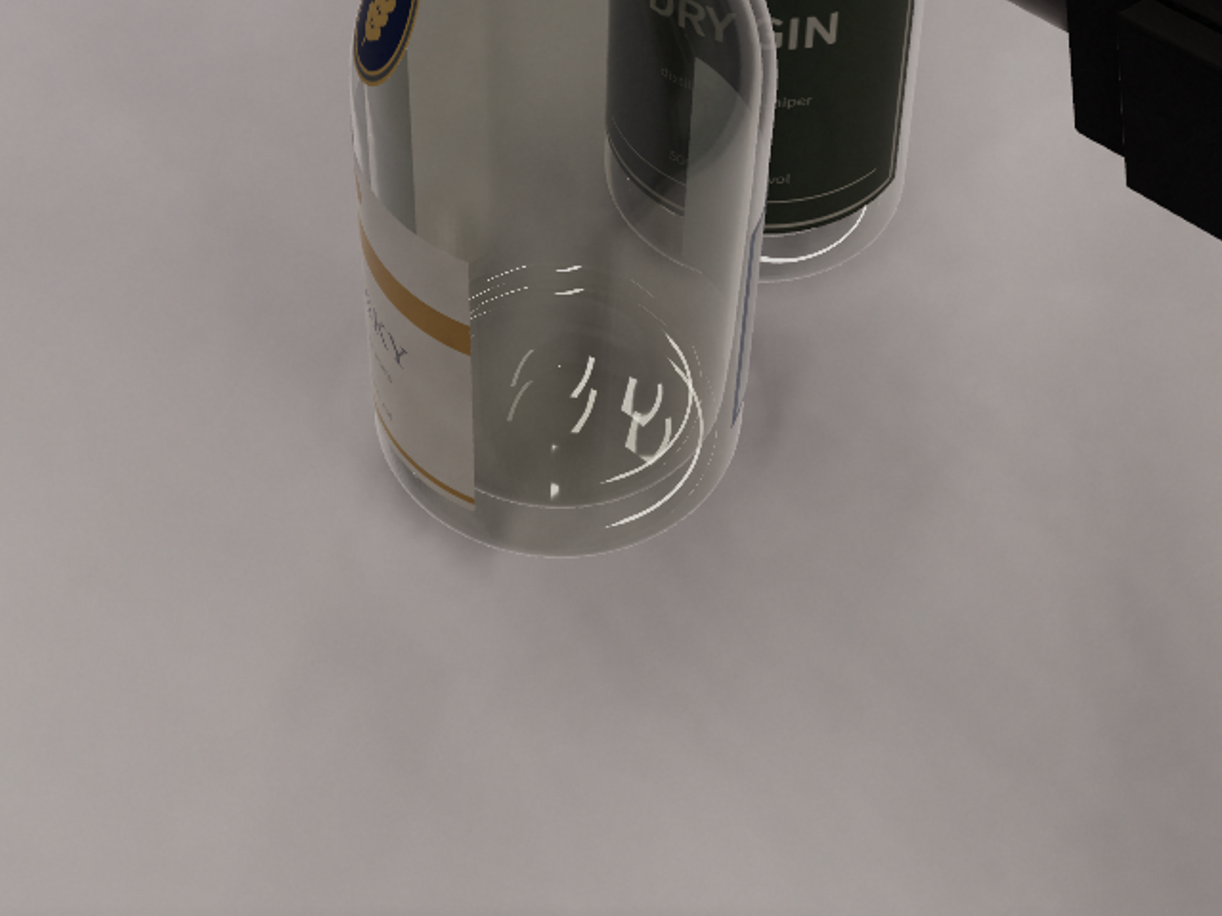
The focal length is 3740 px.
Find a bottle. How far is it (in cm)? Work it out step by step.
Position in the image: (526, 257)
Edges: (355, 194), (763, 230)
Size in pixels = √((763 − 355)² + (230 − 194)²) = 410 px
Physical size ≈ 8.7 cm
Depth = focal length × physical size / size in pixels = 3740 × 8.7 / 410 = 79.4 cm
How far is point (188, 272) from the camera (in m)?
0.93
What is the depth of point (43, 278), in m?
0.93
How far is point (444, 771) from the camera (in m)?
0.82
